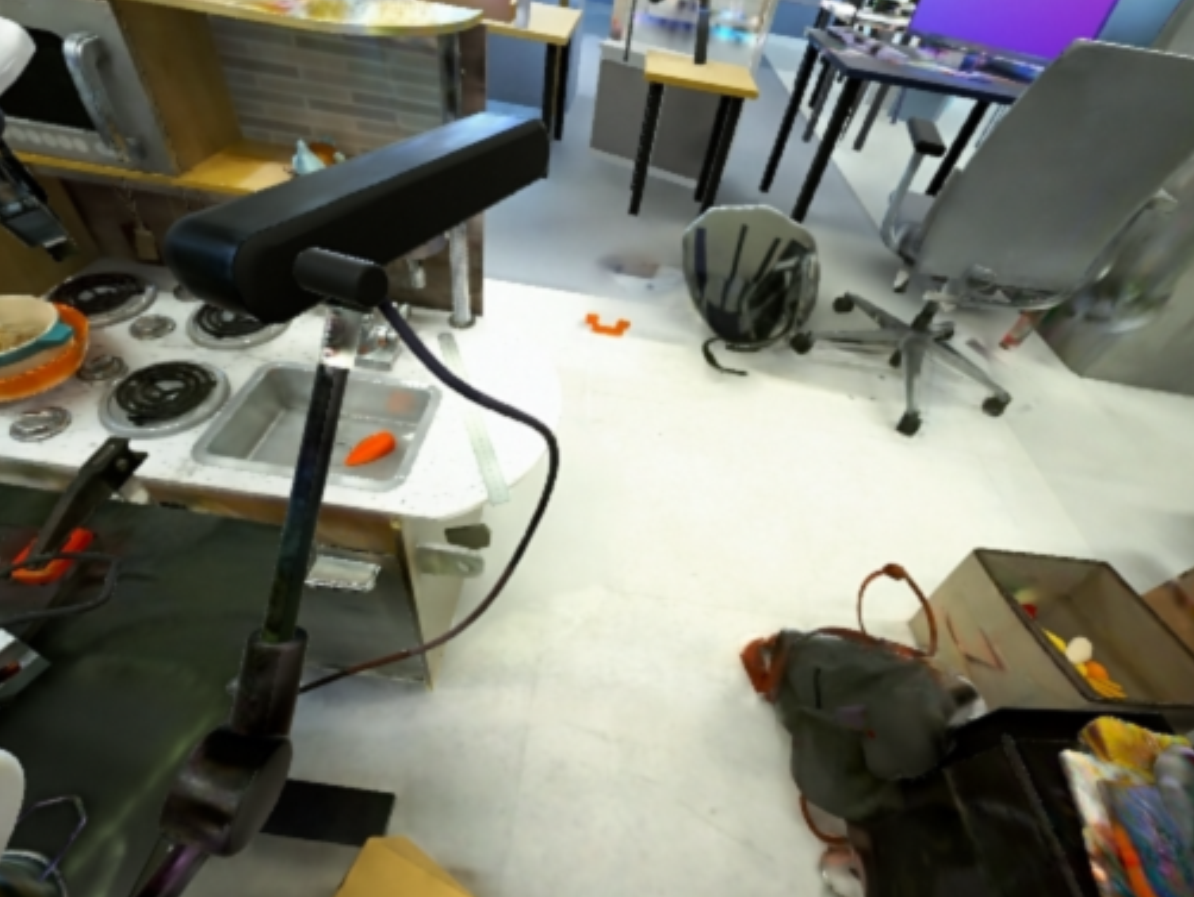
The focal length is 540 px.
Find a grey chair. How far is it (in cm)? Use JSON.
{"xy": [1066, 182], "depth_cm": 127.7}
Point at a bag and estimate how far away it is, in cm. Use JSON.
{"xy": [909, 691], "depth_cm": 81.6}
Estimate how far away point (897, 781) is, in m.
0.80
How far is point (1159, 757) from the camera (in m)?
0.59
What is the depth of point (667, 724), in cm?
100.5
